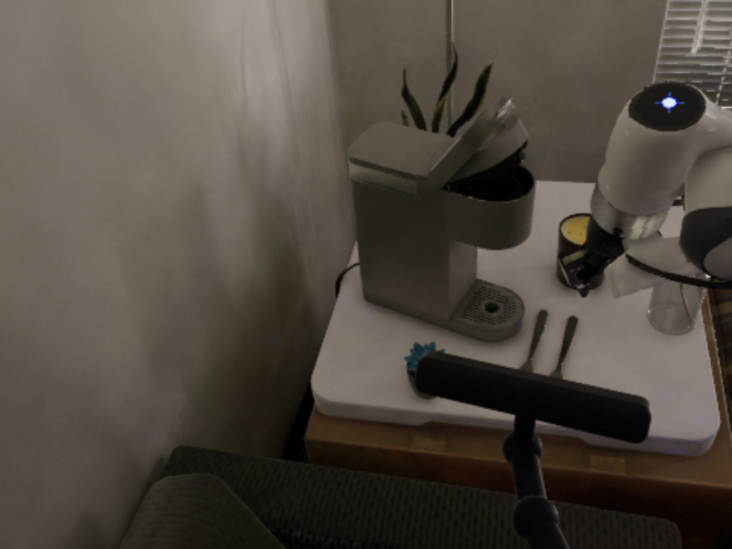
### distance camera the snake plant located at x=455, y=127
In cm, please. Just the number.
140.4

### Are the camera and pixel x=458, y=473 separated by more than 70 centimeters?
Yes.

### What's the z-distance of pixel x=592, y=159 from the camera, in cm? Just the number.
191.0

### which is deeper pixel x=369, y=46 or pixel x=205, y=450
pixel x=369, y=46

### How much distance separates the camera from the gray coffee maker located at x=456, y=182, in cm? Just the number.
104.4

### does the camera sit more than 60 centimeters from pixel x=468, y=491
Yes.

